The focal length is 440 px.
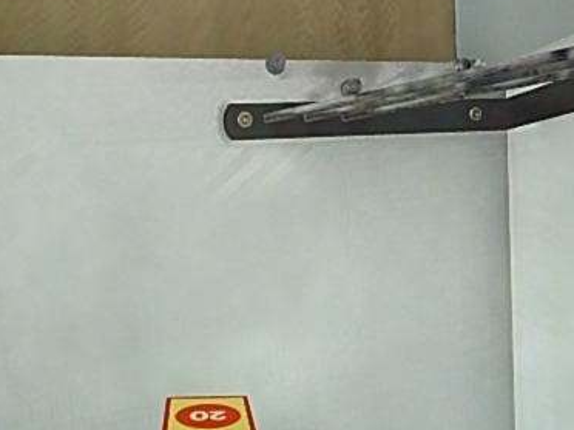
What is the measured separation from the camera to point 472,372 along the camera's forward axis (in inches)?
11.98

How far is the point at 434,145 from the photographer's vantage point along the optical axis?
299mm

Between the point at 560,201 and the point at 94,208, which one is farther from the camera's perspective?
the point at 560,201

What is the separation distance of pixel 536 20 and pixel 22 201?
0.360 m

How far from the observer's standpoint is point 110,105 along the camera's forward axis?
22.3 centimetres

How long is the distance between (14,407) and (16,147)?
0.132m

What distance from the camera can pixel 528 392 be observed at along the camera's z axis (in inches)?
12.07

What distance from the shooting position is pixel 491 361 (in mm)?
310

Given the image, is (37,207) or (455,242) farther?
(455,242)

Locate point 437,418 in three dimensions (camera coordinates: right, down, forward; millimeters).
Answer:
(94, 133, 293)

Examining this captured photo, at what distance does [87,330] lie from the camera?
21.2 centimetres

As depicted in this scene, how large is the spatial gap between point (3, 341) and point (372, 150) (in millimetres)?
231

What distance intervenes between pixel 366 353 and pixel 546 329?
11.2cm

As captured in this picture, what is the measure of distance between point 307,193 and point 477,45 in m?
0.169

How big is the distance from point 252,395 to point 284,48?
20.8cm

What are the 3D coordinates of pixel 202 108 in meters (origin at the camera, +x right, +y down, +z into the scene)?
(-0.048, -0.057, 0.242)

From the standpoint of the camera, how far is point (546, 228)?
295 mm

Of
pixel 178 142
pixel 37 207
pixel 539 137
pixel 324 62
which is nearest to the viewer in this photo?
pixel 37 207

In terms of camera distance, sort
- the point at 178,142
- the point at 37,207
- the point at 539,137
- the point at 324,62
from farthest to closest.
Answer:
the point at 539,137, the point at 324,62, the point at 178,142, the point at 37,207

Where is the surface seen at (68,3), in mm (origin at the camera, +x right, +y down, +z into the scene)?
(-120, -114, 234)

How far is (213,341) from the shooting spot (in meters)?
0.238

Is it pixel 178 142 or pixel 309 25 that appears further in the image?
pixel 309 25

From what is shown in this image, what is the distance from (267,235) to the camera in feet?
0.831
